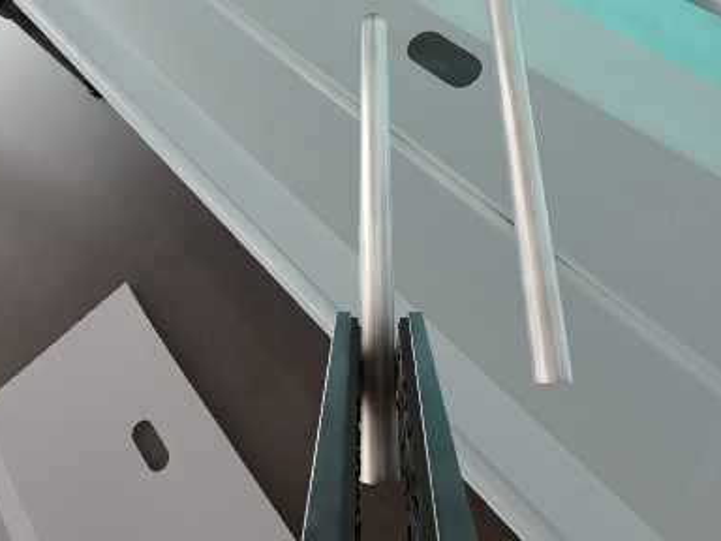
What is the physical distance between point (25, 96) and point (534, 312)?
0.542 metres

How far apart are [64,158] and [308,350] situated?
1.057ft

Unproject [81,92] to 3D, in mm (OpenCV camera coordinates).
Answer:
(-299, -190, 370)

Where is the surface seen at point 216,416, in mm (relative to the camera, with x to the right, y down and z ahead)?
(-107, 109, 255)

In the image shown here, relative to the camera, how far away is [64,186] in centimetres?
33.6

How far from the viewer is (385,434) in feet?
0.309

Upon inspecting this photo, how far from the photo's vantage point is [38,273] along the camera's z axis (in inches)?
12.26

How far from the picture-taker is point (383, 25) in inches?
5.76

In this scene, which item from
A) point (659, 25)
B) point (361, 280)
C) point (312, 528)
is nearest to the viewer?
point (312, 528)

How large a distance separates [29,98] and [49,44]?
0.366ft

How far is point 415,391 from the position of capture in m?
0.077

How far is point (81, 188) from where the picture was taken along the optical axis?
0.333 meters

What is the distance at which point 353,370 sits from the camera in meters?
0.081

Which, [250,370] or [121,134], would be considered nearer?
[250,370]

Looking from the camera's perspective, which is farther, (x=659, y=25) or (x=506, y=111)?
(x=659, y=25)

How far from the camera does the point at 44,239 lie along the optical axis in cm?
32.1

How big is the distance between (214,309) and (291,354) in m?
0.076

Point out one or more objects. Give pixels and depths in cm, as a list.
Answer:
- silver rod (376, 87): 13.3 cm
